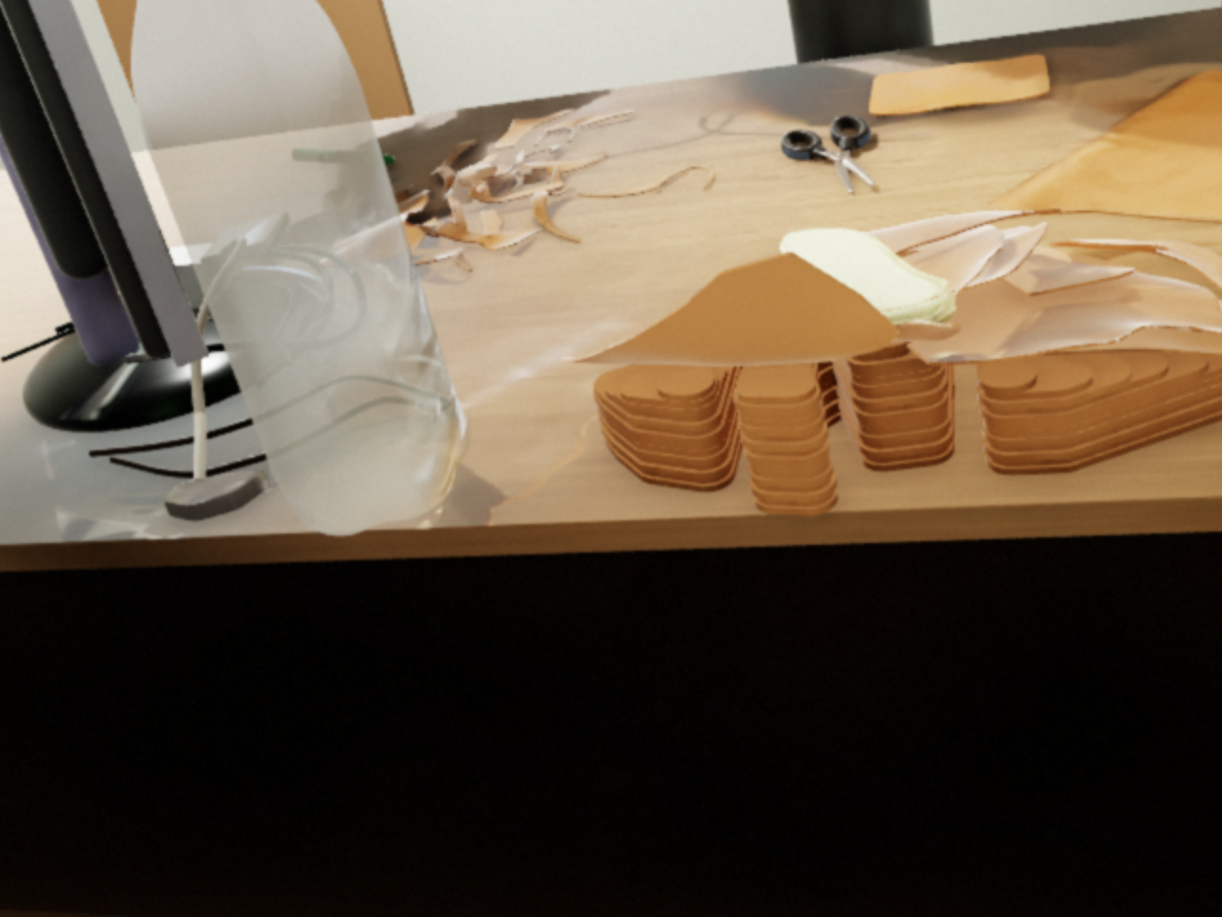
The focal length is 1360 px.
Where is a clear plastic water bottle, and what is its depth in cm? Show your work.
Pixel: (351, 329)
Edge pixels: (182, 235), (386, 167)
Size in the image = √((386 − 182)² + (235 − 167)²) = 215 px
Actual size ≈ 9.5 cm
Distance from the camera = focal length × actual size / size in the image = 1360 × 9.5 / 215 = 60.1 cm
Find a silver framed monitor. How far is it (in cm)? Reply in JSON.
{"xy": [76, 177], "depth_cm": 67.6}
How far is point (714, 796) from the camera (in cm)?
76.4
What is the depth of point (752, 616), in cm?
69.6
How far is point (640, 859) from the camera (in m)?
0.802
